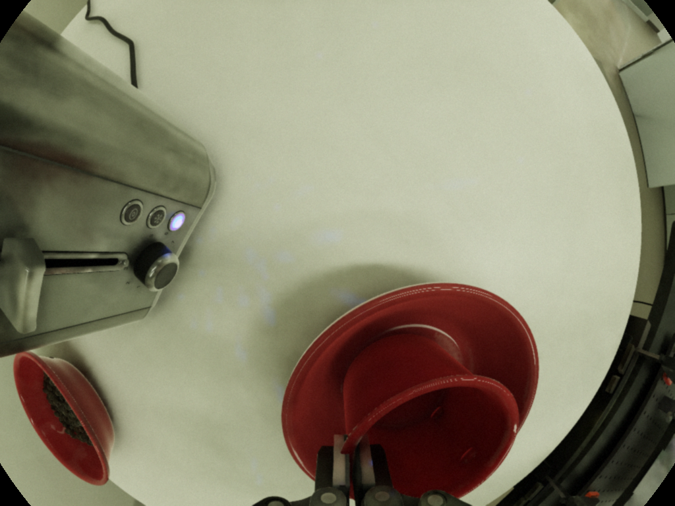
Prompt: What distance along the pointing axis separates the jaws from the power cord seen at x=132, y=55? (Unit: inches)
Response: 2.3 inches more.

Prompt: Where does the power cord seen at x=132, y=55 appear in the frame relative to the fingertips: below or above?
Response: The power cord seen at x=132, y=55 appears above the fingertips in the frame.

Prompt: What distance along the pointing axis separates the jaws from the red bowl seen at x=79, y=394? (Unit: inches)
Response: 1.3 inches more.

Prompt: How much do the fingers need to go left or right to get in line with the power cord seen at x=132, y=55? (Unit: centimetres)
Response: For the power cord seen at x=132, y=55: 20.8 centimetres to the left.

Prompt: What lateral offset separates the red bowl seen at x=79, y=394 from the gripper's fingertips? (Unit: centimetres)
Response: Maybe 24.5 centimetres to the left.

